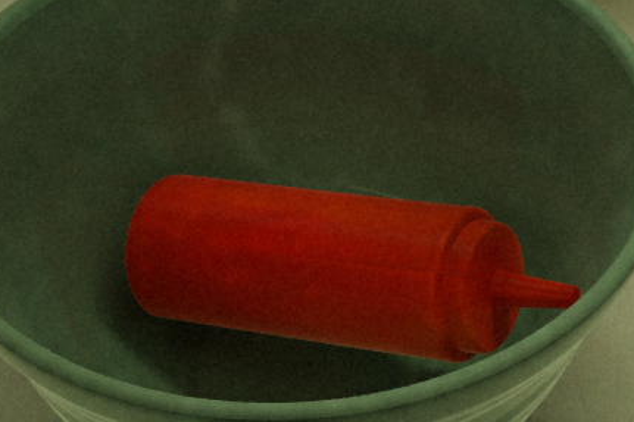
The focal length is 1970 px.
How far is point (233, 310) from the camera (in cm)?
46.4
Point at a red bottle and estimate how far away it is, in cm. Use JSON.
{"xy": [442, 253], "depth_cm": 43.5}
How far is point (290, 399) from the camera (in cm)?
47.8
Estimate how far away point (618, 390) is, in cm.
49.6
